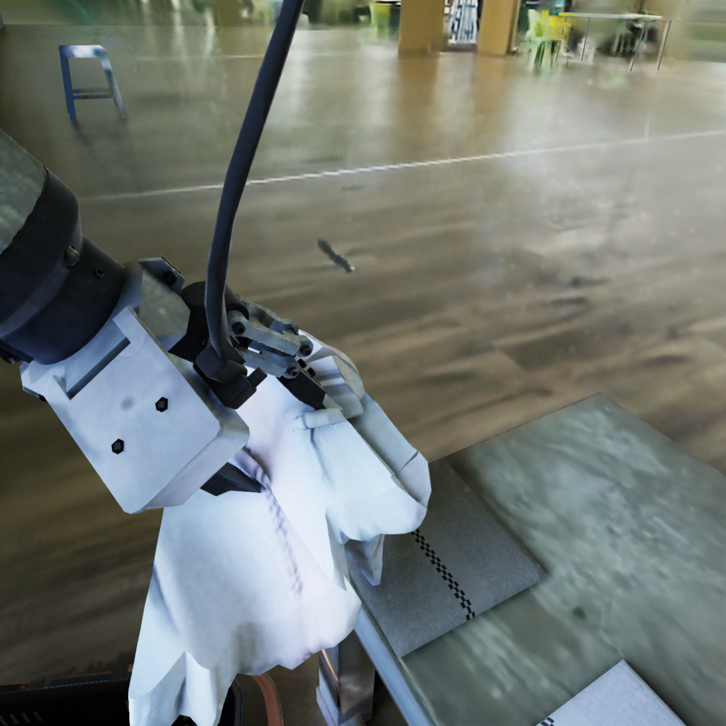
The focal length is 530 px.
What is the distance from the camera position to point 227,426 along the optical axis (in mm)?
179

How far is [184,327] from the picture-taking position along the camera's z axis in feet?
0.684

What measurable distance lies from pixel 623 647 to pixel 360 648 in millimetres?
283

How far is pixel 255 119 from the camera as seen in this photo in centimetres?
12.9

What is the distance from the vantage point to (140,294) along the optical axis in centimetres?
19.2

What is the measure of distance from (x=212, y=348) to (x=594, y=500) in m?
0.468

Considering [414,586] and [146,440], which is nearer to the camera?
[146,440]

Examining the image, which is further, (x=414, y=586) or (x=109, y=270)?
(x=414, y=586)

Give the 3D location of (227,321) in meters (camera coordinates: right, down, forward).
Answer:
(-0.057, -0.018, 0.227)

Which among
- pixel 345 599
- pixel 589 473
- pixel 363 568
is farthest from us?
pixel 589 473

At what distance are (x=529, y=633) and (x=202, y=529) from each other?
0.271 metres

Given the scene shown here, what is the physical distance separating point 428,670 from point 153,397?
321 mm

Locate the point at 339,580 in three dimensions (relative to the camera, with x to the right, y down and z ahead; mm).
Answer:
(-14, 126, 309)

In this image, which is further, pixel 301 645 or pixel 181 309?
pixel 301 645

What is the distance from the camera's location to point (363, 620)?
448 millimetres

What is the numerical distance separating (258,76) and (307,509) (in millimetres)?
235

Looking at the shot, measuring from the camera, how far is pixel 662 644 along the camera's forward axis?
1.341ft

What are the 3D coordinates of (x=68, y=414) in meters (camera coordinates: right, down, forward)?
(-0.100, 0.017, 0.181)

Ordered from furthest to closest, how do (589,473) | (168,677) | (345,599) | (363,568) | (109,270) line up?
(589,473) > (363,568) > (345,599) > (168,677) > (109,270)

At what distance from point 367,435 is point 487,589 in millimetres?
187

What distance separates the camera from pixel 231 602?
1.010 feet

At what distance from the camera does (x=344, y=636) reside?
0.321m

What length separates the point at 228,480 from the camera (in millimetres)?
290
